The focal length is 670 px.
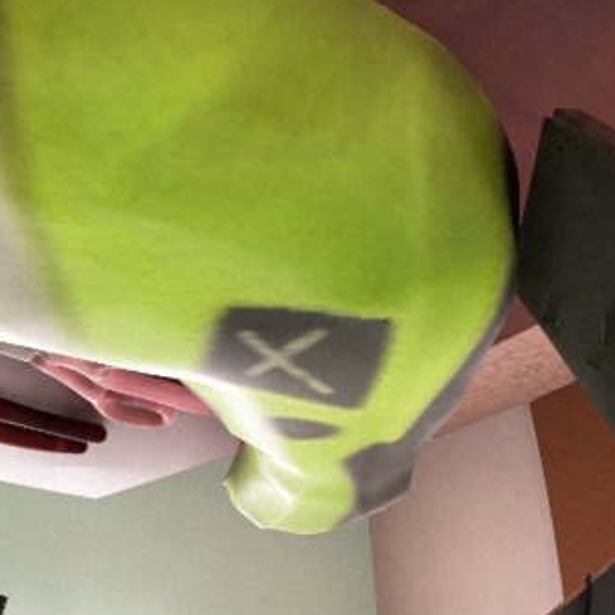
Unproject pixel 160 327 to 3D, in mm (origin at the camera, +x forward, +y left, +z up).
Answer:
(61, 13, -2)

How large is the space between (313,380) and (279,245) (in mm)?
26

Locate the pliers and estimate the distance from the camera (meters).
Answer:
(43, 424), 0.305 meters

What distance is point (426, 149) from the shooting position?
0.210 ft

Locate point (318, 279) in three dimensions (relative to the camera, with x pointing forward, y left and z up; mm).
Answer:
(62, -1, 3)

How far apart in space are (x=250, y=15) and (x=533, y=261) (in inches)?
1.94

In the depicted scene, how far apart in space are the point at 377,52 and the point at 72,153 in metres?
0.03

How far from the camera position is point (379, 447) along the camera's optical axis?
0.367 feet

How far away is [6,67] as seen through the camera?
0.04 meters

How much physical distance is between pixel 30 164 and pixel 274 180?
0.068 ft

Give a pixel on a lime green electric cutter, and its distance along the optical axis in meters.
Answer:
(142, 122), 0.046 meters

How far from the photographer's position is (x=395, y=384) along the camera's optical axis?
0.08 metres

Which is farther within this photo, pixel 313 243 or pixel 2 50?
pixel 313 243

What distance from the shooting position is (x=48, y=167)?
0.134ft

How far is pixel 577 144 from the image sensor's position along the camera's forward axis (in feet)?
0.23

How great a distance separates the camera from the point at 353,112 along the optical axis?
0.06 meters

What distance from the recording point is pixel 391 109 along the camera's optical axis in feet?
0.20
